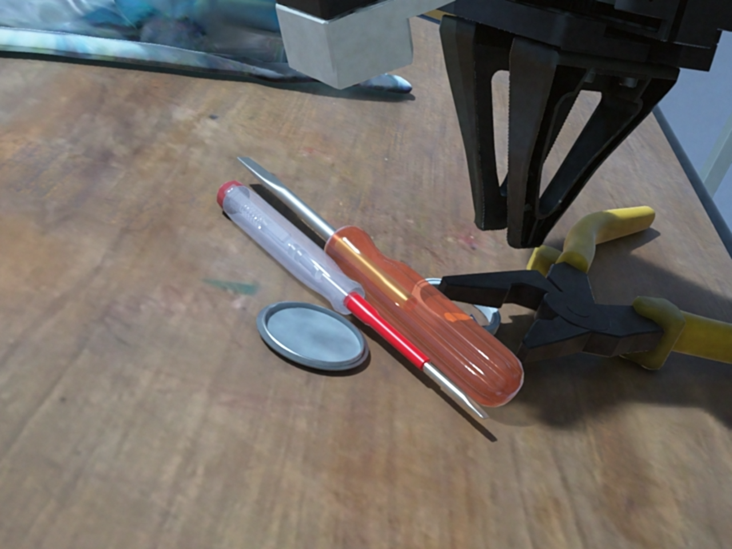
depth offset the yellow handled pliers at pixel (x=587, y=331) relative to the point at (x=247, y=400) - 6 cm
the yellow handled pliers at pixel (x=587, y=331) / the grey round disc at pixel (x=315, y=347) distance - 10 cm
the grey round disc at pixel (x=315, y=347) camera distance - 30 cm
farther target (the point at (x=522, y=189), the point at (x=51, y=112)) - The point at (x=51, y=112)
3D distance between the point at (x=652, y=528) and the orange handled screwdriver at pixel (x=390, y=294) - 11 cm
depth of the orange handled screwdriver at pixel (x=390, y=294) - 33 cm
